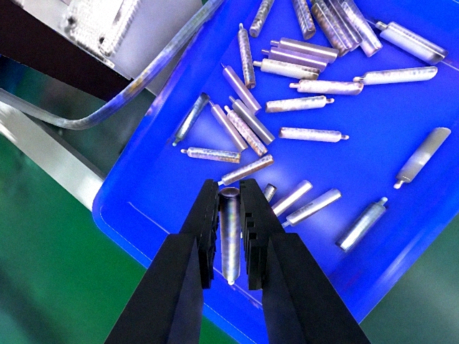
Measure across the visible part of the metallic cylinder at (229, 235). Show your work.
True span ≈ 1.0 cm
Edges: (220, 236), (240, 235)
Span in the image = √((240 − 220)² + (236 − 235)²) = 20 px
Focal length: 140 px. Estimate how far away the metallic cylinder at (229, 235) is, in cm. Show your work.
Distance from the camera = focal length × true span / span in the image = 140 × 1.0 / 20 = 7.0 cm
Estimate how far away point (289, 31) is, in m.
0.15
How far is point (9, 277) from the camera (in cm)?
21.3
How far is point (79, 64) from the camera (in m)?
0.13
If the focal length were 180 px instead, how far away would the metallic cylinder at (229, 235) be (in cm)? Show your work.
Distance from the camera = focal length × true span / span in the image = 180 × 1.0 / 20 = 9.0 cm
